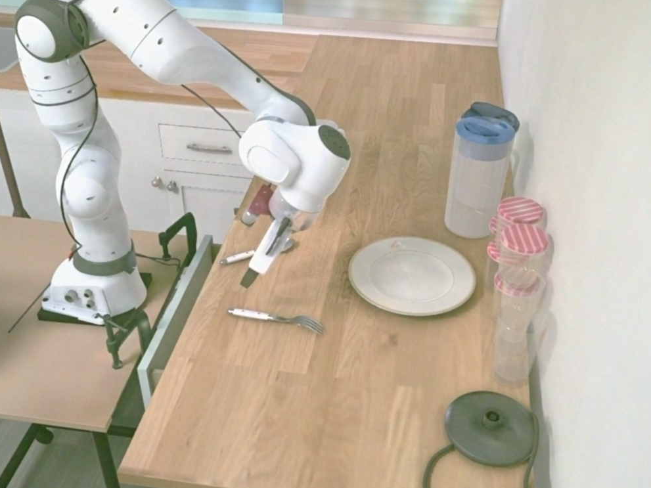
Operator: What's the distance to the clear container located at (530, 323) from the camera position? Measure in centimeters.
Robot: About 123 centimeters.
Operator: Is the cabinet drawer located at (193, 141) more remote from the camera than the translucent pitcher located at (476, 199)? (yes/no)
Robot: Yes.
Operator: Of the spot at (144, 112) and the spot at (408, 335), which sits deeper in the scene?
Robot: The spot at (144, 112).
